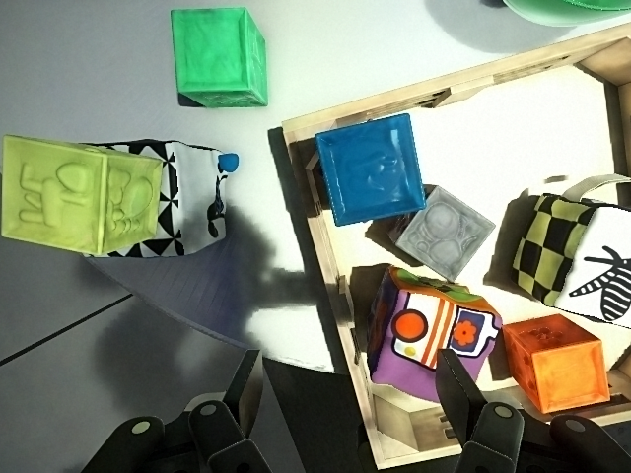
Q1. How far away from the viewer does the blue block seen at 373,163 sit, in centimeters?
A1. About 18 centimeters.

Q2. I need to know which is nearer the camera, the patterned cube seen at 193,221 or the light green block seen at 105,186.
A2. The light green block.

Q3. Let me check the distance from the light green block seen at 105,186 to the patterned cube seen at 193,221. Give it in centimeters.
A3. About 7 centimeters.

